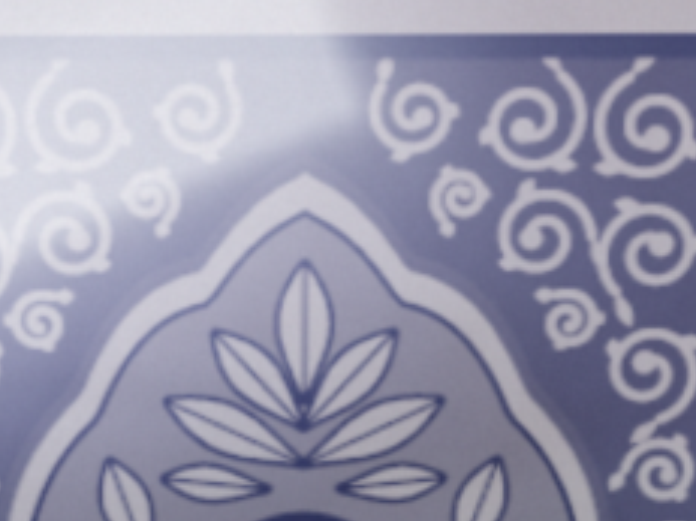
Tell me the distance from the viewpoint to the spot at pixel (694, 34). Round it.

4 in

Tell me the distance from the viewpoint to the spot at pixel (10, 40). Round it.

4 in

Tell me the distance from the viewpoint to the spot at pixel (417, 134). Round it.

4 in

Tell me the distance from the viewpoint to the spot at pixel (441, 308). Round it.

4 in

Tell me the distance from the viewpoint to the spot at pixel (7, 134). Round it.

4 in

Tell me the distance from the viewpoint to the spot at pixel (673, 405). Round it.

4 in

